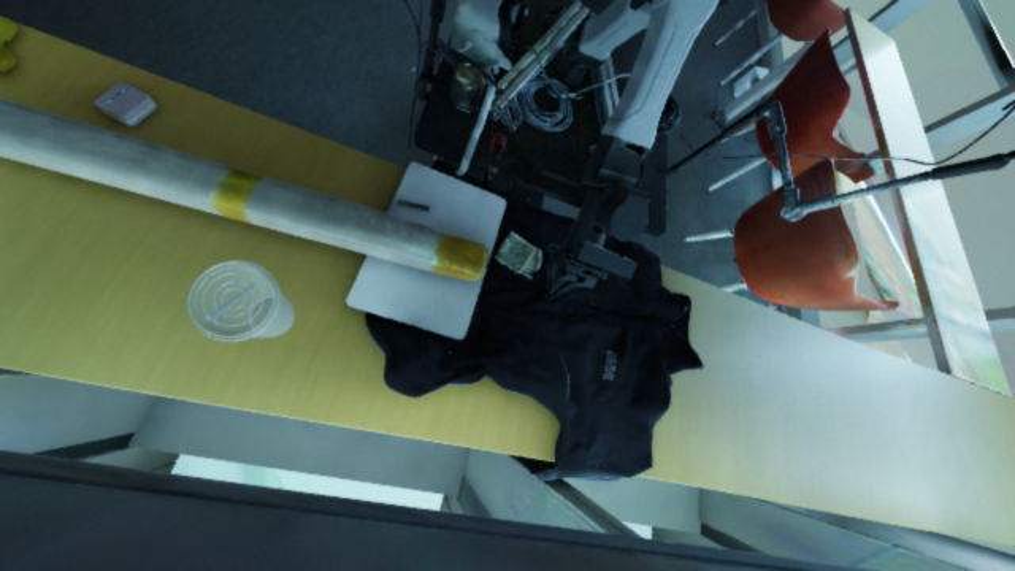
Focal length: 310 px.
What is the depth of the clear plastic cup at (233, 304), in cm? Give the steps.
True size ≈ 9.8 cm
Endpoints: (233, 260), (233, 342)
Size in pixels = 342 − 260 = 82 px
Distance = focal length × true size / size in pixels = 310 × 9.8 / 82 = 37.0 cm
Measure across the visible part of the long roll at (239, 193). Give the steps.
True size ≈ 7.1 cm
Endpoints: (232, 218), (246, 171)
Size in pixels = √((246 − 232)² + (218 − 171)²) = 49 px
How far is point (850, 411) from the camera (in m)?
0.821
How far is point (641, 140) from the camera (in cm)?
45.1
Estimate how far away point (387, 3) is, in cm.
159.2
